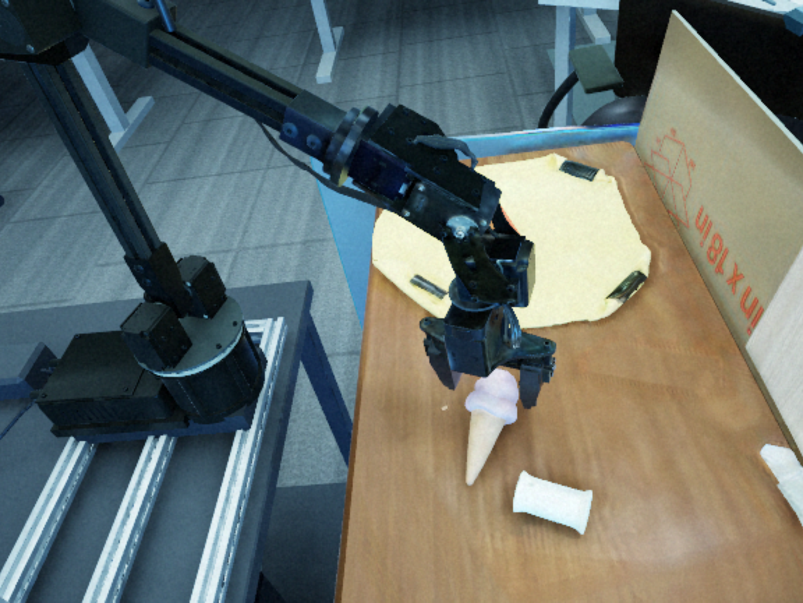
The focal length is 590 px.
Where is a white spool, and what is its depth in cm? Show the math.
Position in the image: (563, 497)
Edge pixels: (516, 492), (589, 513)
Span in pixels = sqrt((589 - 516)**2 + (513 - 492)**2) = 76 px
Real span ~ 5.1 cm
Distance = focal length * real span / span in pixels = 590 * 5.1 / 76 = 39.6 cm
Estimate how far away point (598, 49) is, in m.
1.183
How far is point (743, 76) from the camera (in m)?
1.240
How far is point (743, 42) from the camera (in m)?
1.201
